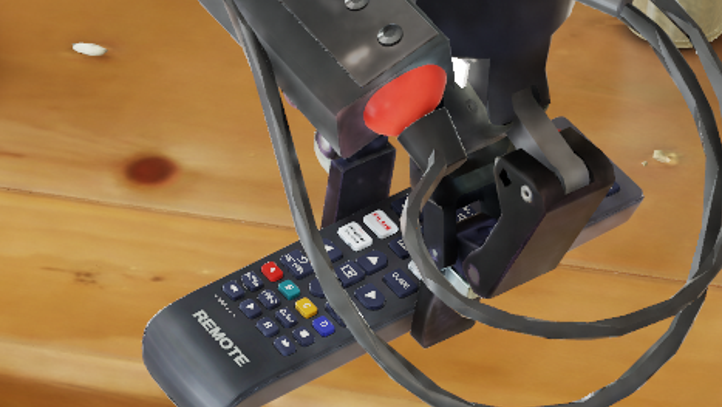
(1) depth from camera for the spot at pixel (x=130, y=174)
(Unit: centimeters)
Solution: approximately 124.5 cm
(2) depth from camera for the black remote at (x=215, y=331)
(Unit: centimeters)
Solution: approximately 101.4 cm
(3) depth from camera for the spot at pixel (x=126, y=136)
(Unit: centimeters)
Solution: approximately 126.2 cm
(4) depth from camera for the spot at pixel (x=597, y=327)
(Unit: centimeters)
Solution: approximately 82.3 cm
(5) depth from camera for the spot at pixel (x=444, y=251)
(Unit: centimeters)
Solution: approximately 99.8 cm
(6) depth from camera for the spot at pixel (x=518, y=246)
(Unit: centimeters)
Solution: approximately 96.4 cm
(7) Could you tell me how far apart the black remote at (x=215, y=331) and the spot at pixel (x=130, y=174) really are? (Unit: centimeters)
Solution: approximately 24.1 cm
